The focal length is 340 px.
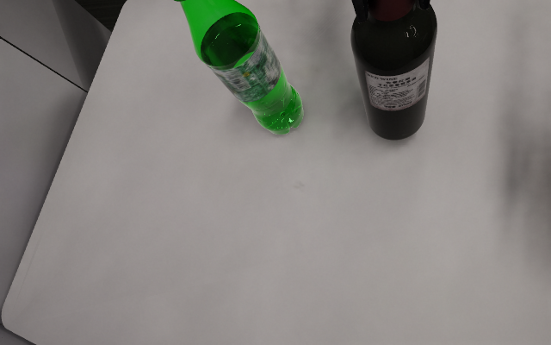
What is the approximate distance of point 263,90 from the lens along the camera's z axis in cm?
35.4

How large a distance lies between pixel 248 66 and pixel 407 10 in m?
0.147

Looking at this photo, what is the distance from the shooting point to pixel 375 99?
0.975 feet

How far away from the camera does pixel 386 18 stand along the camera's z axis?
0.720 ft

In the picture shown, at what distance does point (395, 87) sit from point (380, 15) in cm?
6.6

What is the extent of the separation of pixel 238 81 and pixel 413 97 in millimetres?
159

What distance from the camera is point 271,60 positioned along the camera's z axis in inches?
13.30

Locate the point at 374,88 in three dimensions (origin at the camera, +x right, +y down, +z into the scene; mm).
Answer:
(81, -68, 279)

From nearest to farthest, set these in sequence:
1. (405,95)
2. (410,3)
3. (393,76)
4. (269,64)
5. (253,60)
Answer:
(410,3) < (393,76) < (405,95) < (253,60) < (269,64)

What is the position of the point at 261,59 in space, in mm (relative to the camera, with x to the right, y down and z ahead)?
(-13, -105, 321)

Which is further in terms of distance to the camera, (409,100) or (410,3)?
(409,100)

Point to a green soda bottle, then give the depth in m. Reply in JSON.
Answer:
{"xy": [239, 53], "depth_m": 0.298}

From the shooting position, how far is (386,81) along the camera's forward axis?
0.860 ft

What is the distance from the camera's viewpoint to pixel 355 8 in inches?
8.15

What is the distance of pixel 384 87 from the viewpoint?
0.271m

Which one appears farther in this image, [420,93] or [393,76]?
[420,93]

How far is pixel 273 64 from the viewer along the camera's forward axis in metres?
0.343
